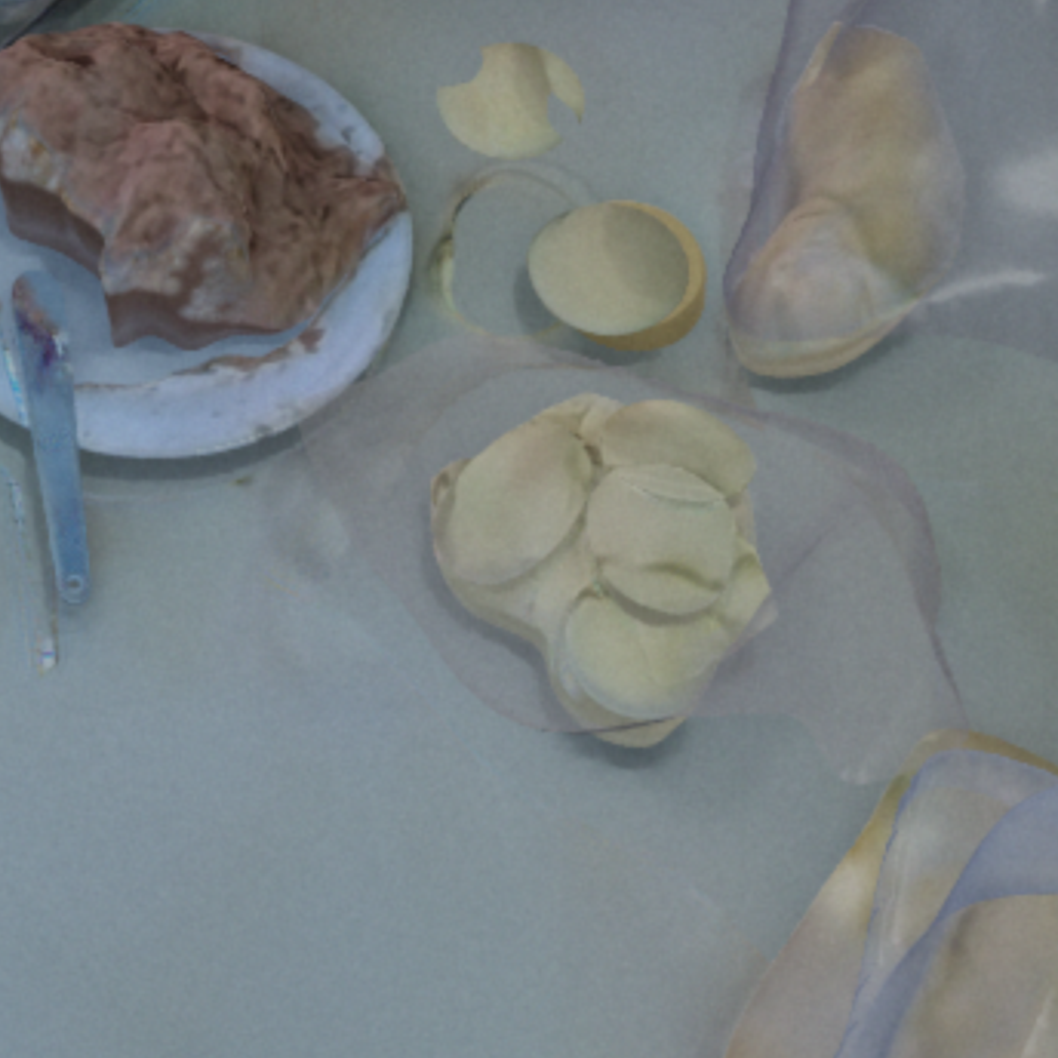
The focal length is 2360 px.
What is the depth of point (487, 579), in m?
0.958
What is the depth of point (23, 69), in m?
1.033
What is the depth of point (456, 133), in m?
1.113
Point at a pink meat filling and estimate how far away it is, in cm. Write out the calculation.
Location: (87, 139)
Edges: (13, 43), (312, 316)
Span in pixels = sqrt((312 - 13)^2 + (316 - 43)^2) = 405 px
Actual span ≈ 17.9 cm
Distance from the camera = focal length * actual span / span in pixels = 2360 * 17.9 / 405 = 104.3 cm
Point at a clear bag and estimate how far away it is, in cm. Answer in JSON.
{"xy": [979, 29], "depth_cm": 101.0}
